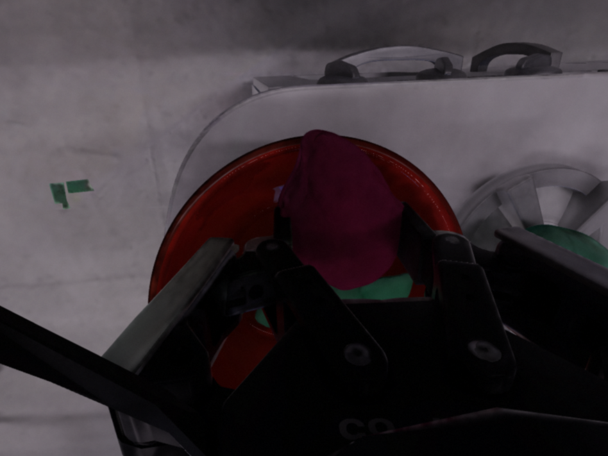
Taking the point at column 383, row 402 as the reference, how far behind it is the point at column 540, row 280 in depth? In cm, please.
~5.0 centimetres.
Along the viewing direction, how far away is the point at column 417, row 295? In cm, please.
~21.4 centimetres.
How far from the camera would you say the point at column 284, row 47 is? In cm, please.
~58.3 centimetres.
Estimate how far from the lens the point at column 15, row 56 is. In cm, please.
~50.9 centimetres.
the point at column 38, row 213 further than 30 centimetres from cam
Yes.
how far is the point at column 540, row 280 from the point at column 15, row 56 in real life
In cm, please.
~73.0 centimetres.
